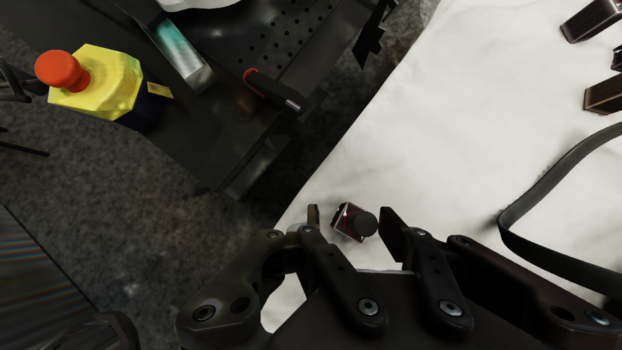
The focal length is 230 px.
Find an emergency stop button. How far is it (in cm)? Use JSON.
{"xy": [95, 82], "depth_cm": 26.7}
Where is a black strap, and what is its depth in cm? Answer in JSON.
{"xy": [556, 259], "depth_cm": 15.0}
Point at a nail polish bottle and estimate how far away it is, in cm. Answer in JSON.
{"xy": [591, 20], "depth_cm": 24.2}
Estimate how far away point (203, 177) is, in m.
0.319
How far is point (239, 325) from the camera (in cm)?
6.6
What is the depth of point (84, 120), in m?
1.079
